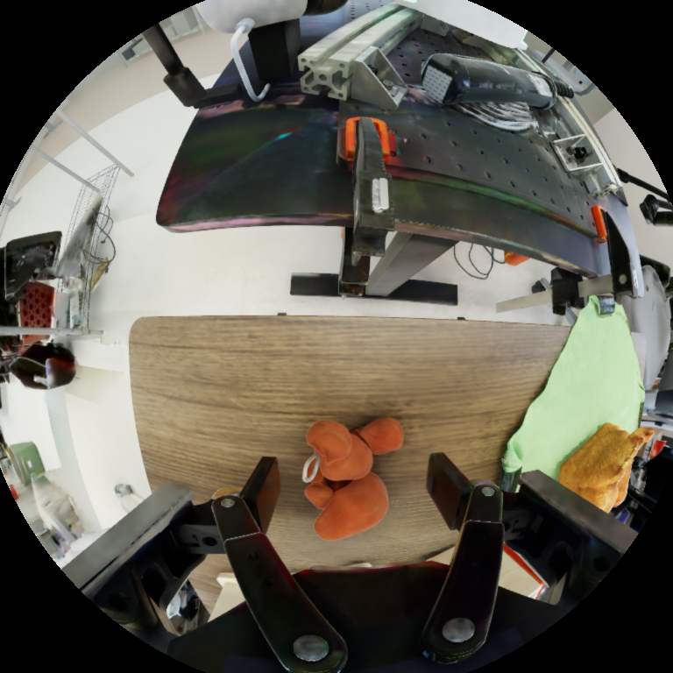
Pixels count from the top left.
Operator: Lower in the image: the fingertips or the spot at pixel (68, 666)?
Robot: In the image, the spot at pixel (68, 666) appears lower than the fingertips.
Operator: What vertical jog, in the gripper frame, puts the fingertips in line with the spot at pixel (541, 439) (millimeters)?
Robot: It's 21 millimeters down in the gripper's frame.
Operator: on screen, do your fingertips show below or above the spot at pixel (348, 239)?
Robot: The fingertips appear below the spot at pixel (348, 239) in the shot.
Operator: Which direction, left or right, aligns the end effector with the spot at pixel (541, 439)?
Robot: Right, I think.
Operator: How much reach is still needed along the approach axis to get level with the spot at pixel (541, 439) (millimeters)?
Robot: Estimated 33 millimeters.
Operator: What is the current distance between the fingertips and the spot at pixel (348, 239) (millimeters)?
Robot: It measures 165 millimeters.
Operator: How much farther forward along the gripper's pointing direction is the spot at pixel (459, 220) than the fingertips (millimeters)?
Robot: About 29 millimeters, forward only.
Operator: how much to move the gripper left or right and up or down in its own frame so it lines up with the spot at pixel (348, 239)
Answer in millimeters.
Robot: It's 2 millimeters right and 147 millimeters up.
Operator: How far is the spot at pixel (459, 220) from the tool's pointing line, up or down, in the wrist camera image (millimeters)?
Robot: It's 149 millimeters up.
